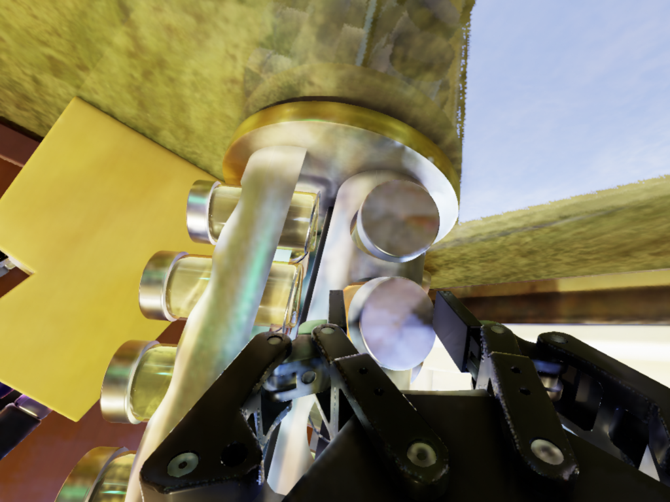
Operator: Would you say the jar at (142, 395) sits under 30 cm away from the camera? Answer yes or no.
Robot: yes
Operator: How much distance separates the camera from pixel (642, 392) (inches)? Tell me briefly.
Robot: From where the picture was taken, pixel (642, 392) is about 3.5 in away.
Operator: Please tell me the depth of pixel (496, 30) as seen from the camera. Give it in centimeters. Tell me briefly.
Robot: The z-distance from the camera to pixel (496, 30) is 15.1 cm.
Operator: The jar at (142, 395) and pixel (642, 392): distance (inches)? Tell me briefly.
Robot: The estimated distance from pixel (642, 392) to the jar at (142, 395) is 7.9 in.
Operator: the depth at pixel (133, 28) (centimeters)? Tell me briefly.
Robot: From the lens, pixel (133, 28) is about 18.8 cm away.
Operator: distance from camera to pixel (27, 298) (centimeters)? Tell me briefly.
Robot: Pixel (27, 298) sits 21.1 cm from the camera.
